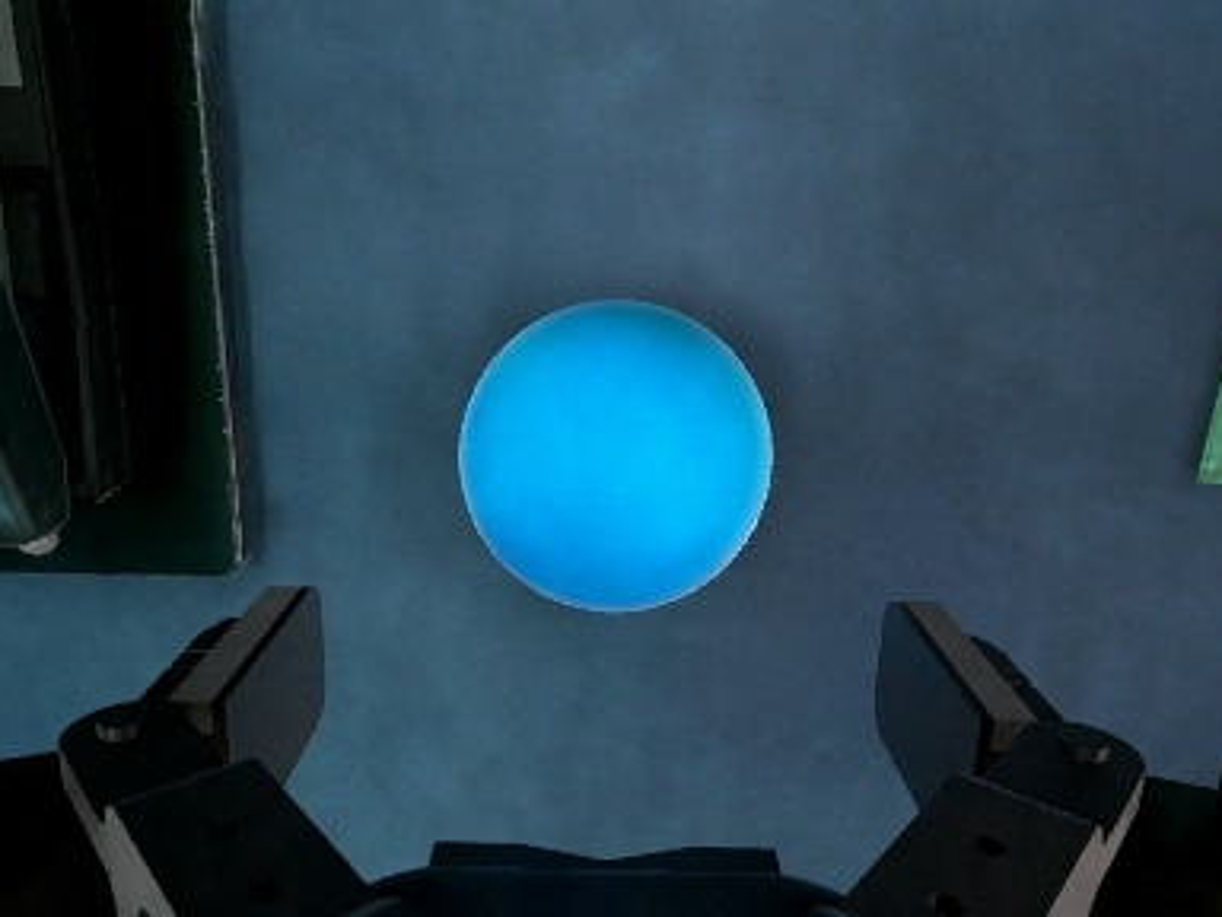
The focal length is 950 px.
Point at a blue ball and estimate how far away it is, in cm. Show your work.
Location: (612, 405)
Endpoints: (504, 566), (725, 345)
Apparent span = sqrt((725 - 504)^2 + (566 - 345)^2) = 313 px
True span ≈ 5.9 cm
Depth = focal length * true span / apparent span = 950 * 5.9 / 313 = 17.9 cm
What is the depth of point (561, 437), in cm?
16.6
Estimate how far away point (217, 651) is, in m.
0.12
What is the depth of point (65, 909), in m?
0.10
